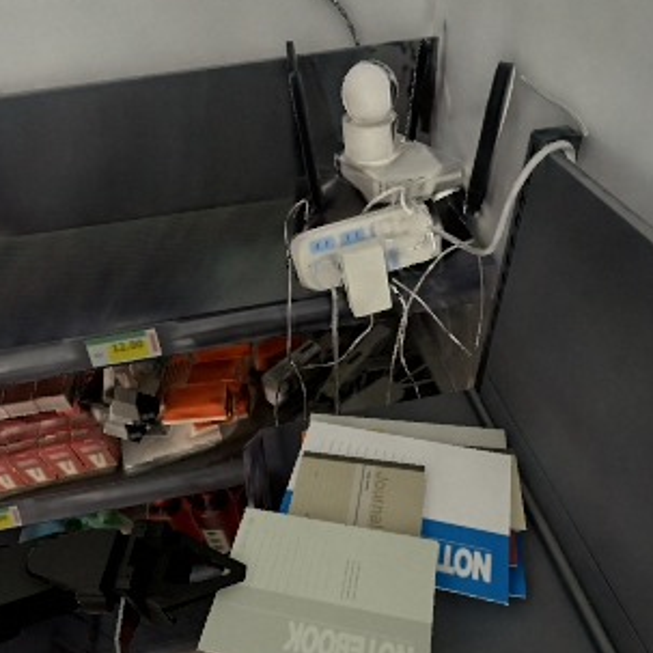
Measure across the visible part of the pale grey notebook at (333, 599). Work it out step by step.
True size ≈ 17.5 cm
Opposite edges: (246, 579), (432, 622)
Size in pixels = √((432 − 246)² + (622 − 579)²) = 191 px
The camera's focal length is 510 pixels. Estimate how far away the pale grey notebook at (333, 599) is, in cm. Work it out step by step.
Distance = focal length × true size / size in pixels = 510 × 17.5 / 191 = 46.7 cm
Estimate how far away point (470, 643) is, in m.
0.506
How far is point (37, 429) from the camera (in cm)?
83.2
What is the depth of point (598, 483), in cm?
47.1
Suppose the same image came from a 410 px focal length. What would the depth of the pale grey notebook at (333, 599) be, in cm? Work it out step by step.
Distance = focal length × true size / size in pixels = 410 × 17.5 / 191 = 37.6 cm
